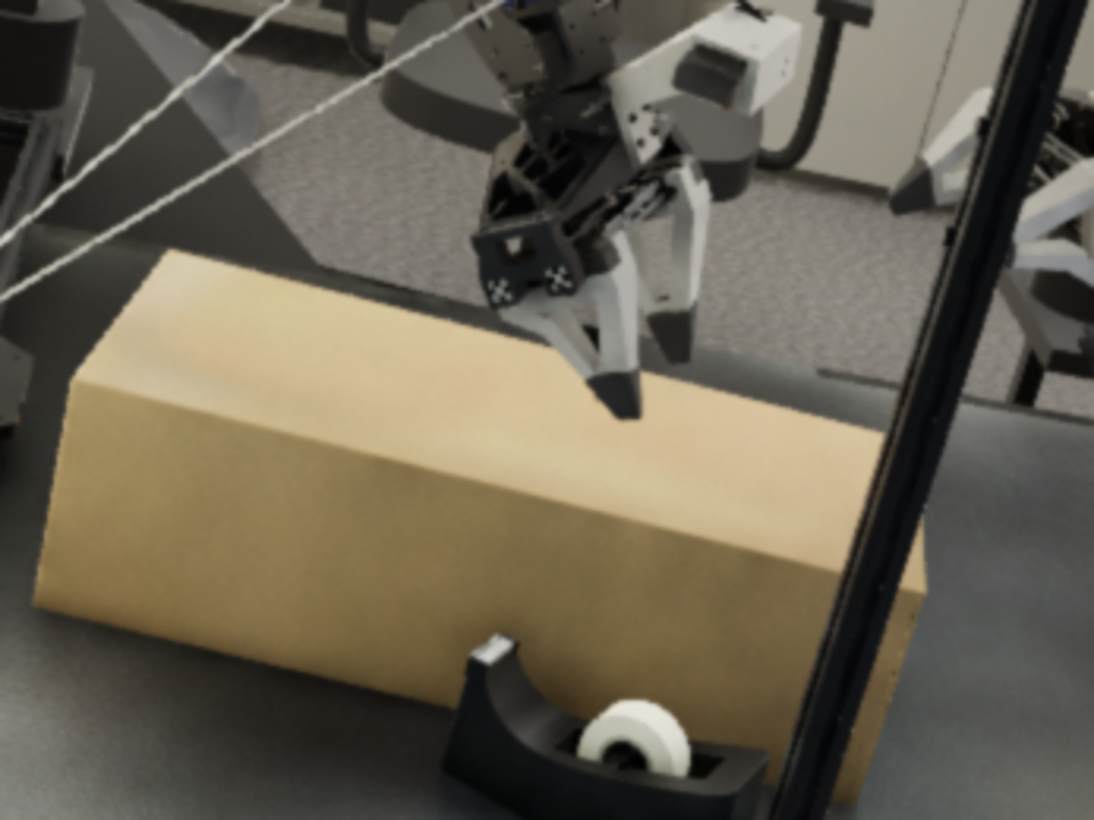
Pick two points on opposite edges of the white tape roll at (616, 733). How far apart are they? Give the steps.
Actual size ≈ 4.8 cm
Edges: (586, 729), (687, 741)
Apparent size = √((687 − 586)² + (741 − 729)²) = 102 px
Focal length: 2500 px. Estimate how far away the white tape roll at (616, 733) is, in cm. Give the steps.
Distance from the camera = focal length × actual size / apparent size = 2500 × 4.8 / 102 = 117.6 cm
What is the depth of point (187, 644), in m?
1.251
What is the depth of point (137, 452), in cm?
120.8
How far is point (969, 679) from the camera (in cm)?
144.4
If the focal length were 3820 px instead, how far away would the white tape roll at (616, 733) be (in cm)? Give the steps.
Distance from the camera = focal length × actual size / apparent size = 3820 × 4.8 / 102 = 179.8 cm
